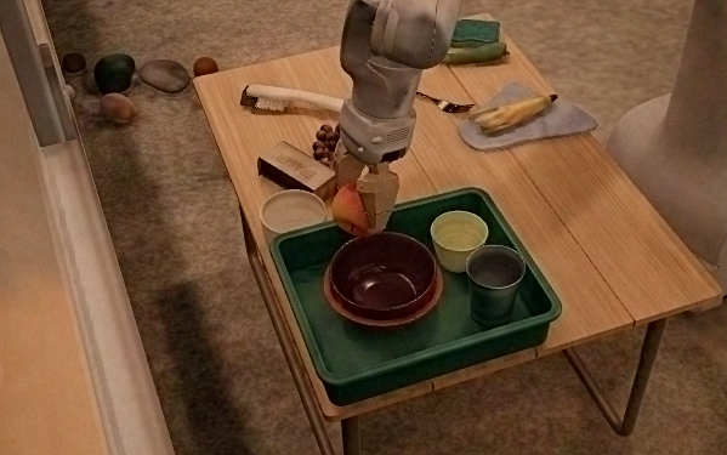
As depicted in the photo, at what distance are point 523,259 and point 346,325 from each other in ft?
0.855

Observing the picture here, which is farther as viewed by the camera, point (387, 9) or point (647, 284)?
point (647, 284)

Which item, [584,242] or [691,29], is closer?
[584,242]

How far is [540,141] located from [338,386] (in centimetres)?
64.0

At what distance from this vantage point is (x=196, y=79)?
69.62 inches

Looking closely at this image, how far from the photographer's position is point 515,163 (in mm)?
1577

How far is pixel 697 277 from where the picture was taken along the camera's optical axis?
1.387 meters

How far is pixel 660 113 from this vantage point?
189.3 cm

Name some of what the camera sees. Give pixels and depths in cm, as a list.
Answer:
- grey blue cloth (557, 117): 164.7 cm
- orange bowl (338, 306): 129.7 cm
- grey cup (482, 266): 132.1 cm
- dark purple bowl (402, 282): 136.6 cm

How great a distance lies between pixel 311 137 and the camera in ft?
5.376

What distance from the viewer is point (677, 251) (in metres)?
1.424

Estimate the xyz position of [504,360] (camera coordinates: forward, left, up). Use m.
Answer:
(1.290, -0.188, -0.179)

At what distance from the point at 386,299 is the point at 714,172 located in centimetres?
74.6

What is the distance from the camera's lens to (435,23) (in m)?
1.075

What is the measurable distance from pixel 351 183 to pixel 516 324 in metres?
0.284

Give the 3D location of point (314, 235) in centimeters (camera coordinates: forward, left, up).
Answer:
(137.8, 6.9, -1.2)

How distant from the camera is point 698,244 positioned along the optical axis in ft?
5.796

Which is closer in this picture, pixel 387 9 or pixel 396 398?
pixel 387 9
